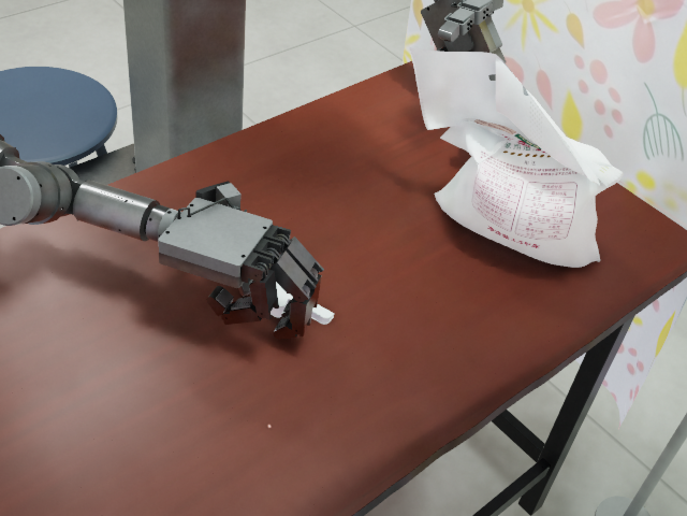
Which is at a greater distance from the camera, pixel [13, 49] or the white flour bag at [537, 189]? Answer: Pixel [13, 49]
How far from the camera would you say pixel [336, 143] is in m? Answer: 1.41 m
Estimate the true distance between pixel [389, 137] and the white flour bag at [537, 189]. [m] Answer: 0.33 m
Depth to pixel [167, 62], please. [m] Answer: 1.35 m
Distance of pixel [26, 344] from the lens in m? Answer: 1.08 m
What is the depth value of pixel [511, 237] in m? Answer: 1.21 m
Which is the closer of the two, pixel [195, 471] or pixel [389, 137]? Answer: Pixel [195, 471]
